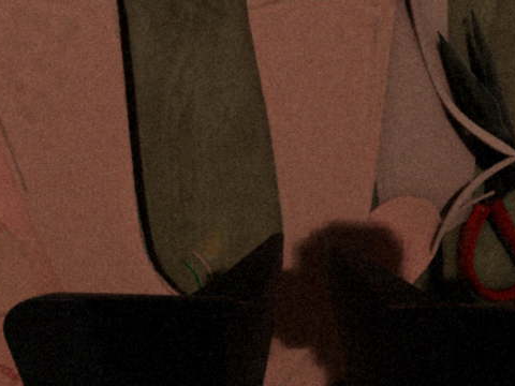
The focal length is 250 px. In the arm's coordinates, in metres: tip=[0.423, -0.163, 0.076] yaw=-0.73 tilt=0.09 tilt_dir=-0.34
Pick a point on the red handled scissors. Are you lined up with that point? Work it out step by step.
Red handled scissors: pixel (494, 121)
Spot straight below the gripper: (291, 204)
Error right in the picture ≈ 0.124 m
Error up in the picture ≈ 0.058 m
Picture right, in the arm's axes = (cos(yaw), sin(yaw)) = (cos(-0.73), sin(-0.73)) = (0.745, -0.667)
Picture up, in the arm's axes = (-sin(yaw), cos(yaw)) = (0.667, 0.745)
Move = error right · picture right + error up · picture up = 0.124 · (0.745, -0.667) + 0.058 · (0.667, 0.745) = (0.131, -0.039) m
Goal = tip + move = (0.423, -0.163) + (0.131, -0.039) = (0.554, -0.202) m
Distance to move = √(0.131² + (-0.039)²) = 0.137 m
Lined up (within 0.02 m)? 0.137 ≥ 0.02, so no
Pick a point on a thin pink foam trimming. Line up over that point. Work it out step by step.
Thin pink foam trimming: pixel (490, 142)
Spot straight below the gripper: (291, 204)
Error right in the picture ≈ 0.117 m
Error up in the picture ≈ 0.046 m
Picture right, in the arm's axes = (cos(yaw), sin(yaw)) = (cos(-0.73), sin(-0.73)) = (0.745, -0.667)
Picture up, in the arm's axes = (-sin(yaw), cos(yaw)) = (0.667, 0.745)
Move = error right · picture right + error up · picture up = 0.117 · (0.745, -0.667) + 0.046 · (0.667, 0.745) = (0.118, -0.044) m
Goal = tip + move = (0.423, -0.163) + (0.118, -0.044) = (0.541, -0.207) m
Distance to move = √(0.118² + (-0.044)²) = 0.126 m
Lined up to begin with (within 0.02 m)? 0.126 ≥ 0.02, so no
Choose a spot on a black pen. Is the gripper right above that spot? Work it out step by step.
Black pen: pixel (439, 284)
Spot straight below the gripper: (291, 204)
Error right in the picture ≈ 0.116 m
Error up in the picture ≈ -0.062 m
Picture right, in the arm's axes = (cos(yaw), sin(yaw)) = (cos(-0.73), sin(-0.73)) = (0.745, -0.667)
Picture up, in the arm's axes = (-sin(yaw), cos(yaw)) = (0.667, 0.745)
Move = error right · picture right + error up · picture up = 0.116 · (0.745, -0.667) + (-0.062) · (0.667, 0.745) = (0.045, -0.124) m
Goal = tip + move = (0.423, -0.163) + (0.045, -0.124) = (0.468, -0.287) m
Distance to move = √(0.045² + (-0.124)²) = 0.132 m
Lined up (within 0.02 m)? 0.132 ≥ 0.02, so no
